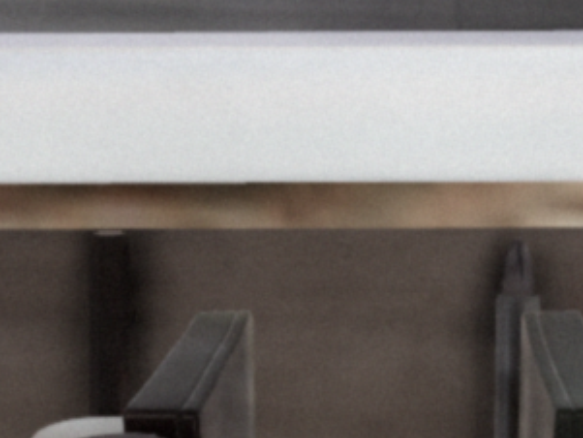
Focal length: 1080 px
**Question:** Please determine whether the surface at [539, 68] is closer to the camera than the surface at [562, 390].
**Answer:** No.

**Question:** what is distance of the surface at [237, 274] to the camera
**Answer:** Approximately 26 centimetres.

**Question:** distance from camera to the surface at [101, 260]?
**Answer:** The depth is 25 centimetres.

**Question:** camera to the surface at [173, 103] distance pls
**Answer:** The camera is 14 centimetres from the surface at [173, 103].

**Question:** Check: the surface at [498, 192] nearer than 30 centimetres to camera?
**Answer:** Yes.

